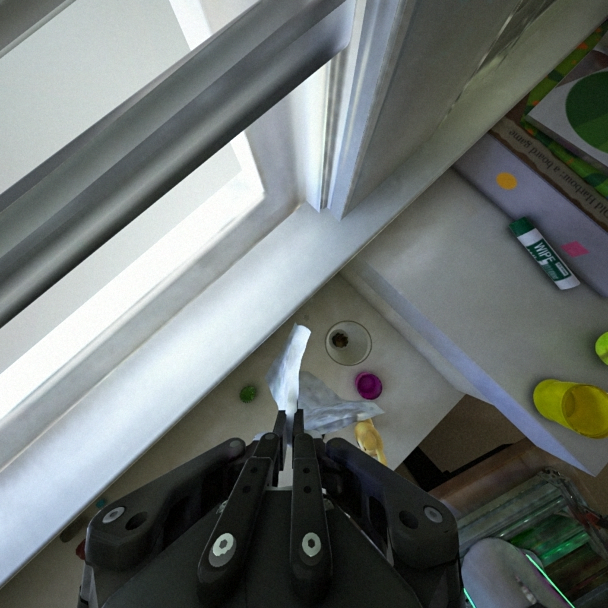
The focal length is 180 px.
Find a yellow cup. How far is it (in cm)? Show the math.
Pixel: (589, 400)
Opposite edges: (568, 428), (574, 383)
Span in pixels = √((574 − 568)² + (428 − 383)²) = 45 px
Physical span ≈ 5.3 cm
Depth = focal length × physical span / span in pixels = 180 × 5.3 / 45 = 21.2 cm
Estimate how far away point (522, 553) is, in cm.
37.7
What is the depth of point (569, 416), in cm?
22.9
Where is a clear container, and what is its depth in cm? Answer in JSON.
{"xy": [345, 354], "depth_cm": 42.4}
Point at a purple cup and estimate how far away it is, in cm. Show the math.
Pixel: (369, 390)
Opposite edges: (359, 394), (377, 377)
Span in pixels = √((377 − 359)² + (394 − 377)²) = 25 px
Physical span ≈ 5.8 cm
Depth = focal length × physical span / span in pixels = 180 × 5.8 / 25 = 41.8 cm
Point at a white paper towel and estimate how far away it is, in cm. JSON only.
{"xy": [287, 383], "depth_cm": 16.6}
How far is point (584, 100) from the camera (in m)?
0.224
